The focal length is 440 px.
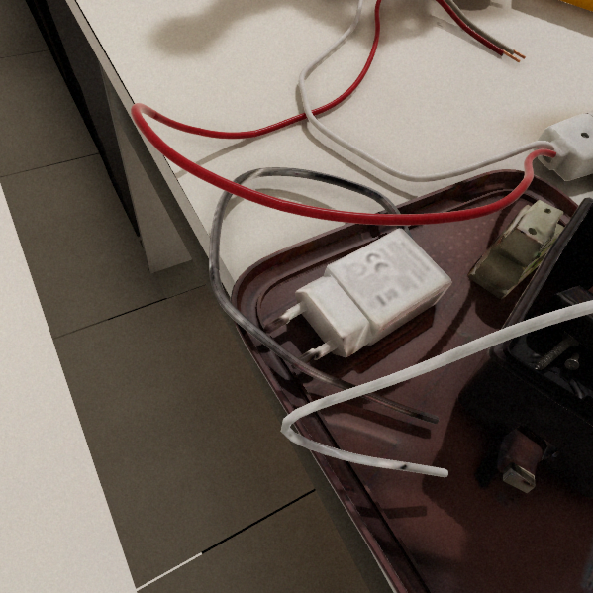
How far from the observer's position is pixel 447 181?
9.77 inches

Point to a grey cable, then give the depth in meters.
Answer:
(214, 280), 0.175 meters

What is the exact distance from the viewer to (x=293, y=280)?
0.195 meters

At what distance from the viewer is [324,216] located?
0.136 metres

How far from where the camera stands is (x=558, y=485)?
0.518 ft

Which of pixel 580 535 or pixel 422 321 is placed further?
pixel 422 321

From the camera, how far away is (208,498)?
80.8 cm

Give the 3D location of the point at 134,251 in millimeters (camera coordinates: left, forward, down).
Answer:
(404, 1091, -108)

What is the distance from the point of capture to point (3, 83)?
136.1 cm

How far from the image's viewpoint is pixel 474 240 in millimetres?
223

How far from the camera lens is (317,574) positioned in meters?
0.766

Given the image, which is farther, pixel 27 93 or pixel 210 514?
pixel 27 93

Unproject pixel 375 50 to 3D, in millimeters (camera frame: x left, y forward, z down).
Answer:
(-51, 304, -159)

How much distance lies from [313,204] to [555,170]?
5.65 inches

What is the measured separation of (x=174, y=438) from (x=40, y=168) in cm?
84.3

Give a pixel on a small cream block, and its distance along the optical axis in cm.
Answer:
(541, 227), 18.7 cm

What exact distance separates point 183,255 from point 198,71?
831 millimetres

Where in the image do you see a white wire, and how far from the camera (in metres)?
[467, 22], 0.337 metres

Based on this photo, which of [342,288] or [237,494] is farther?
[237,494]

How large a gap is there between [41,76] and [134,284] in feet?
2.822
